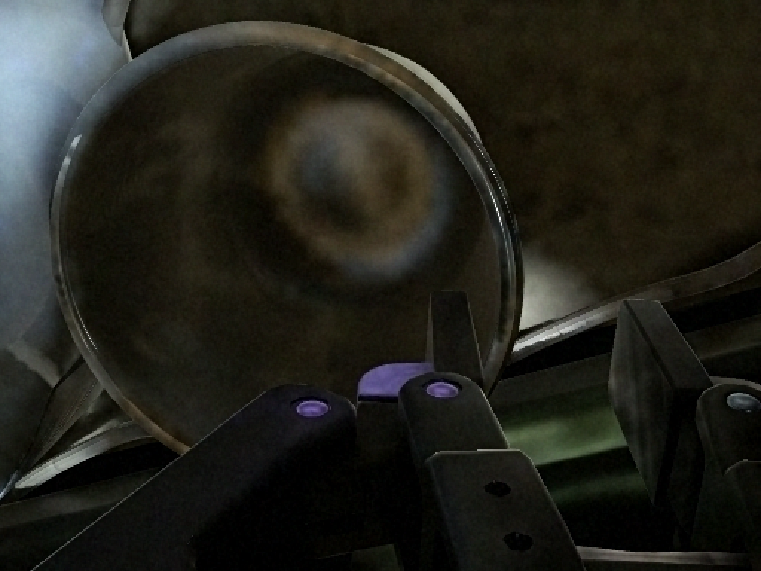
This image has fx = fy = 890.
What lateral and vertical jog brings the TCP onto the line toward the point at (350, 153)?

The move is 41mm left and 12mm up.

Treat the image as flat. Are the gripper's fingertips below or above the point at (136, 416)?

In the image, the gripper's fingertips are above the point at (136, 416).

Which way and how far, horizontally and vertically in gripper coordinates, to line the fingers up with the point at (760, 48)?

You'd move 65mm right and 45mm up.

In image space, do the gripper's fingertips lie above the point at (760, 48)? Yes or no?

No.

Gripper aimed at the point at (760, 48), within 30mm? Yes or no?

No.

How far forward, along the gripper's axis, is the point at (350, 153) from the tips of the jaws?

98mm forward.

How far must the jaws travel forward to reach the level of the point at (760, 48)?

81mm ahead.

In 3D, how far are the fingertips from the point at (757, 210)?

The point at (757, 210) is 107mm away.

